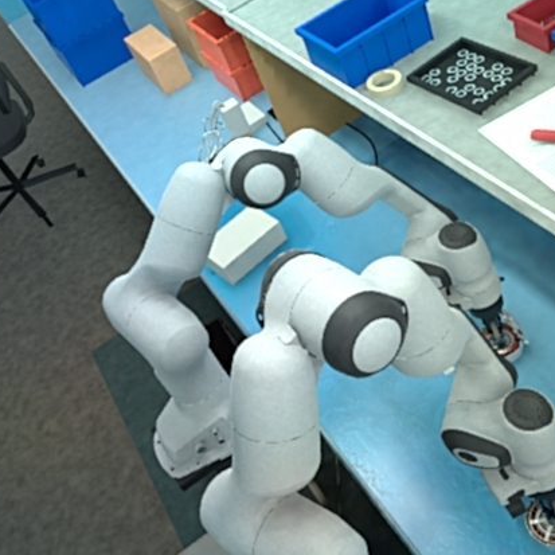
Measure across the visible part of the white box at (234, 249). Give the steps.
Physical size ≈ 21.8 cm
Edge pixels: (212, 269), (273, 217)
Size in pixels = sqrt((273 - 212)^2 + (269 - 217)^2) = 80 px
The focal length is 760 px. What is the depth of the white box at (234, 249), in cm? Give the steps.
Depth = focal length * physical size / size in pixels = 760 * 21.8 / 80 = 207.1 cm
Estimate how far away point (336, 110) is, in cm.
235.6
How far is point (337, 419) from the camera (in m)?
1.655
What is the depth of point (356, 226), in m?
2.065
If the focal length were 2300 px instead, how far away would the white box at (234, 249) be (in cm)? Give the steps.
Depth = focal length * physical size / size in pixels = 2300 * 21.8 / 80 = 626.8 cm
